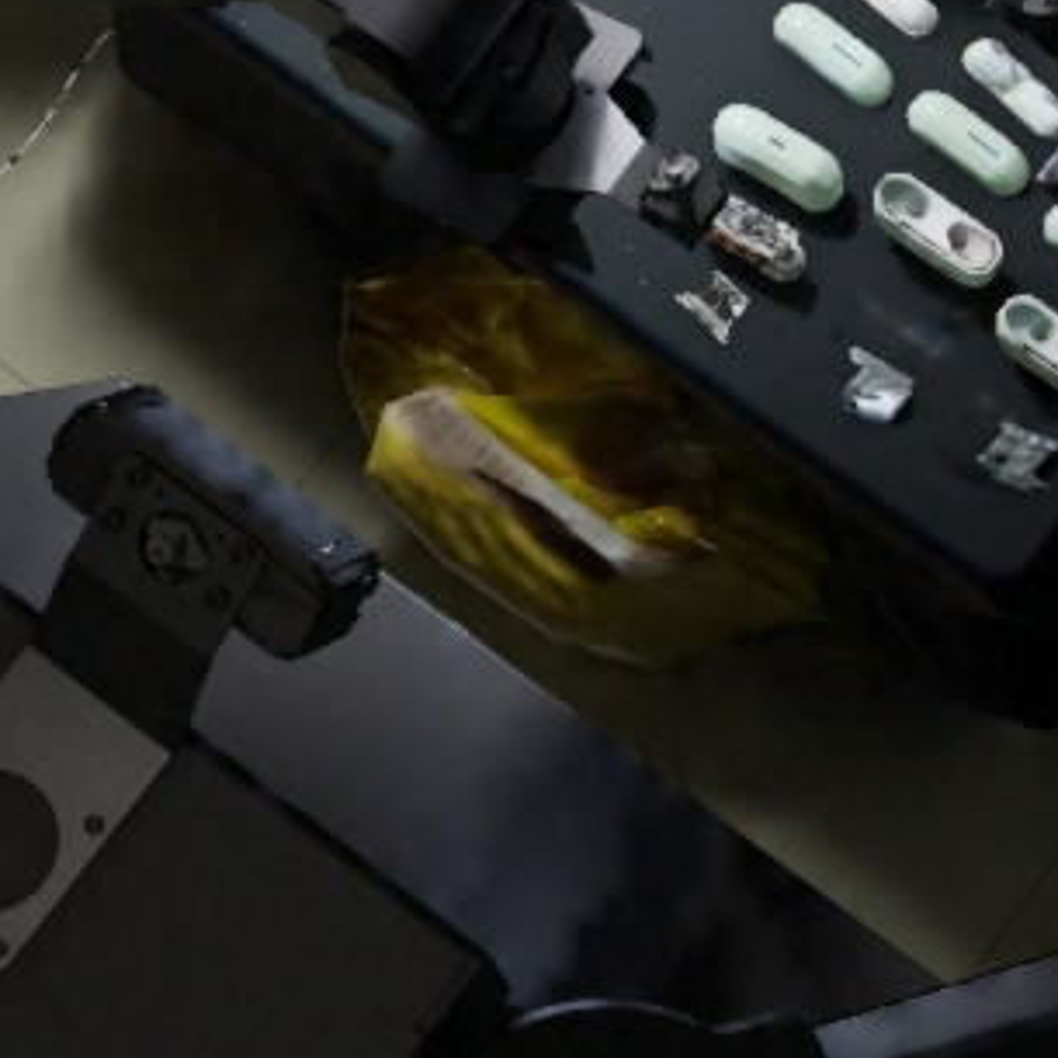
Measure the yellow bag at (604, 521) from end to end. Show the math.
Real size ≈ 21.1 cm
Endpoints: (401, 399), (776, 624)
Size in pixels = √((776 - 401)² + (624 - 399)²) = 437 px
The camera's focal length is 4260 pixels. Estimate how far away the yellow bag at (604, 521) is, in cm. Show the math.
Depth = focal length · real size / size in pixels = 4260 · 21.1 / 437 = 205.7 cm
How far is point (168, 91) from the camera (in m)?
2.097
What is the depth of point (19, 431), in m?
1.848
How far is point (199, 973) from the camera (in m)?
1.171
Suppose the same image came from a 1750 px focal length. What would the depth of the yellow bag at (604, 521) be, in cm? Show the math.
Depth = focal length · real size / size in pixels = 1750 · 21.1 / 437 = 84.5 cm
